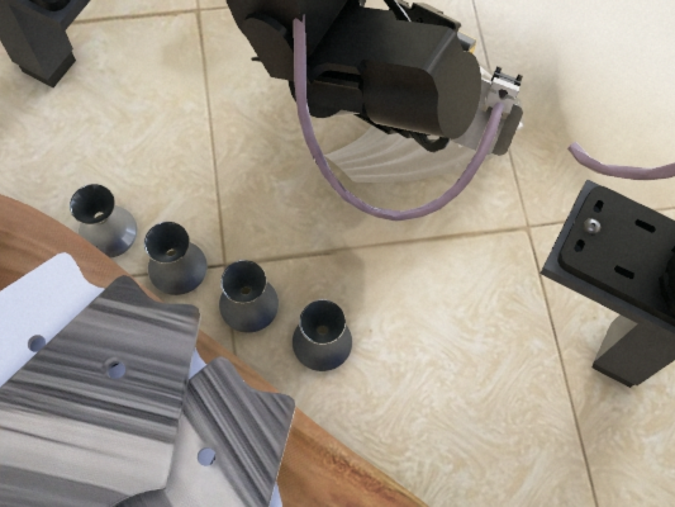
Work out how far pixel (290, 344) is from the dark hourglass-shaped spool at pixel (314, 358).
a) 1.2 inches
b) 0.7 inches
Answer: a
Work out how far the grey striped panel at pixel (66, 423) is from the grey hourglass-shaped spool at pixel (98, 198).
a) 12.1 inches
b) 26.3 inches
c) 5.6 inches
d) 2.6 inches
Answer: a
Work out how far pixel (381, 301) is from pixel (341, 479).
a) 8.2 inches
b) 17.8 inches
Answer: a
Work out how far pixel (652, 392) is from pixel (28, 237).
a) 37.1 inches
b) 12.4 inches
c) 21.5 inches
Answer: c
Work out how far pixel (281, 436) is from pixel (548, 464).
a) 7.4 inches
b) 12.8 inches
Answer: b
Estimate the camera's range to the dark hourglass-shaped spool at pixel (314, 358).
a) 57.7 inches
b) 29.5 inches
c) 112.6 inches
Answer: b
